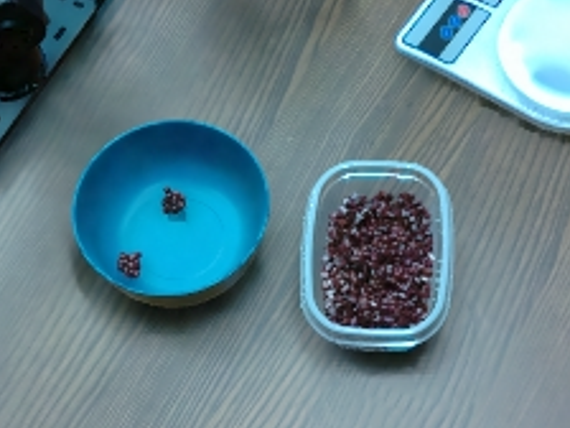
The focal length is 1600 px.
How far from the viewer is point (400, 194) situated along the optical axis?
4.459ft

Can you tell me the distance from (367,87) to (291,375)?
0.946 ft

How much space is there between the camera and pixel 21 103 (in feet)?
4.723

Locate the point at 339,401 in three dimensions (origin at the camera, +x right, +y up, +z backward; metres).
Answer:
(0.045, -0.154, -1.327)

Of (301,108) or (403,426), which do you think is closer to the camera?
(403,426)

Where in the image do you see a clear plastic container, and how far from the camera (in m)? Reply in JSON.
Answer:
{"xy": [423, 187], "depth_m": 1.344}

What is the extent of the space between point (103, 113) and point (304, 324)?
0.929ft

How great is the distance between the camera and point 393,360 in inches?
52.78

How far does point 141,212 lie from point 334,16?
269mm

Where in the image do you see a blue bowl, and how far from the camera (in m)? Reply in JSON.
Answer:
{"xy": [225, 192], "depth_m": 1.415}

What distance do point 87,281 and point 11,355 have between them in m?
0.092

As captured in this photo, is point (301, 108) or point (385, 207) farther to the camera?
point (301, 108)

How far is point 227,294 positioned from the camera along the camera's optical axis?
137.7 centimetres

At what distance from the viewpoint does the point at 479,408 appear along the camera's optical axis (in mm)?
1317

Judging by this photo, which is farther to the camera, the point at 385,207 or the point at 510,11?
the point at 510,11

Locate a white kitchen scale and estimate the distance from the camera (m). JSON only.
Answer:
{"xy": [568, 77], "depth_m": 1.411}

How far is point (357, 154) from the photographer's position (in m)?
1.433

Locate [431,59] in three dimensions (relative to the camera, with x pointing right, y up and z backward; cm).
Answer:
(13.2, 13.9, -145.0)

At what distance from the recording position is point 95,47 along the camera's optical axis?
1.502 meters

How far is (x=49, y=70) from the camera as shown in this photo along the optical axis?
4.773 feet
